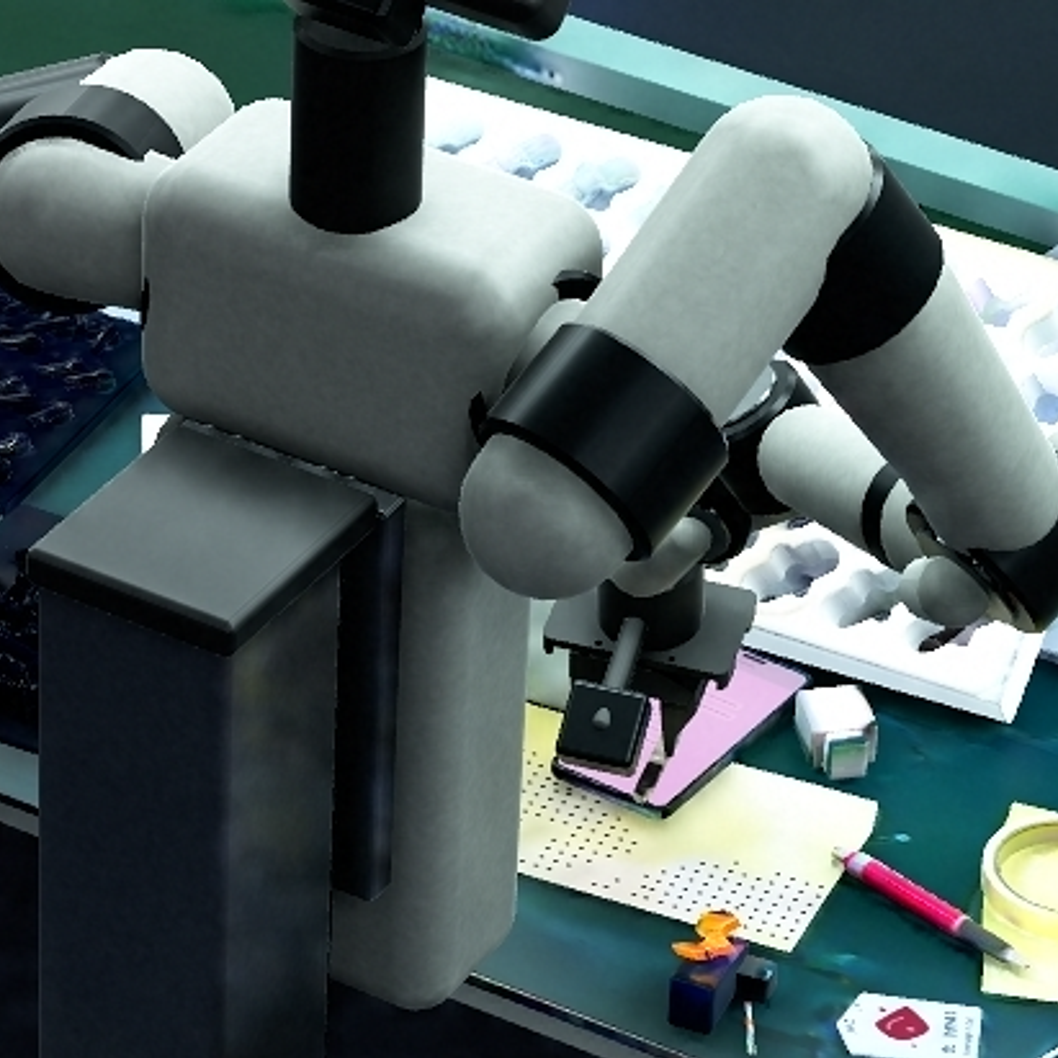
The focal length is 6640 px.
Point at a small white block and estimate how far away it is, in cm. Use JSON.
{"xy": [840, 732], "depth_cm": 360.3}
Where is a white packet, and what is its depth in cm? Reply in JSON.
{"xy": [884, 1015], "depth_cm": 343.6}
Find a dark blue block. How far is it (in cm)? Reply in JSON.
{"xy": [727, 966], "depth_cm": 342.7}
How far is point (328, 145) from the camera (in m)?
2.94
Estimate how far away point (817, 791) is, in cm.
359.6
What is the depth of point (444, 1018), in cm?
462.2
